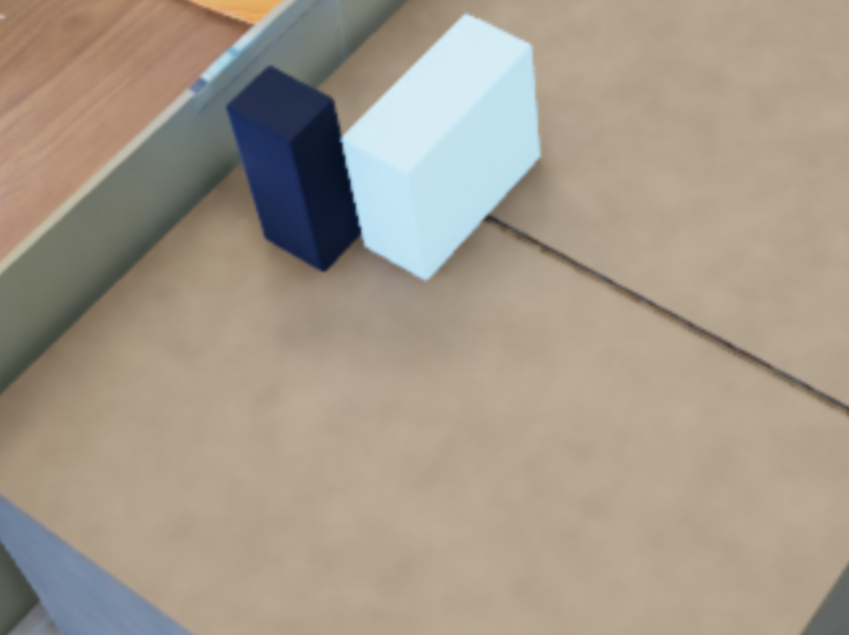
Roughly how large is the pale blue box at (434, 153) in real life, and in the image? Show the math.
Actual span: about 12.2 cm
Edges: (361, 234), (532, 47)
Span in pixels = sqrt((532 - 361)^2 + (234 - 47)^2) = 253 px
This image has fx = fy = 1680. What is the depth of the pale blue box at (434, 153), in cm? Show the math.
Depth = focal length * actual span / span in pixels = 1680 * 12.2 / 253 = 81.0 cm
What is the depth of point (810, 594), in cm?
69.9
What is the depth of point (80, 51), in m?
1.06
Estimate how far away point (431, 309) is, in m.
0.80
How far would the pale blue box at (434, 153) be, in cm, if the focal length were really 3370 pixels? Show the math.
Depth = focal length * actual span / span in pixels = 3370 * 12.2 / 253 = 162.5 cm
